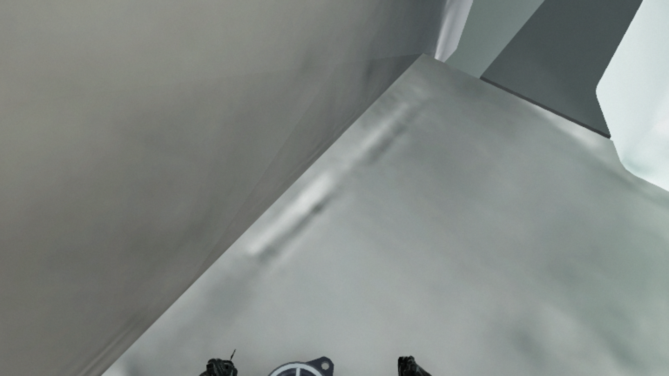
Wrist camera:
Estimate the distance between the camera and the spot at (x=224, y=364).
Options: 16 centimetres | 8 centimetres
8 centimetres
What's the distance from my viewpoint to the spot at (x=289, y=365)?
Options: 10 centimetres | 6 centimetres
10 centimetres
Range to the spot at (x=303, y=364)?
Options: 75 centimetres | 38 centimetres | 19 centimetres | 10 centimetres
10 centimetres
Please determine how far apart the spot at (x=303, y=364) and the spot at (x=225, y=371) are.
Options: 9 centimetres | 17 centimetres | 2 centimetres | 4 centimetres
2 centimetres
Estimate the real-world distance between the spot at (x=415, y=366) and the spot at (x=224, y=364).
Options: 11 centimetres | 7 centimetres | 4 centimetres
4 centimetres
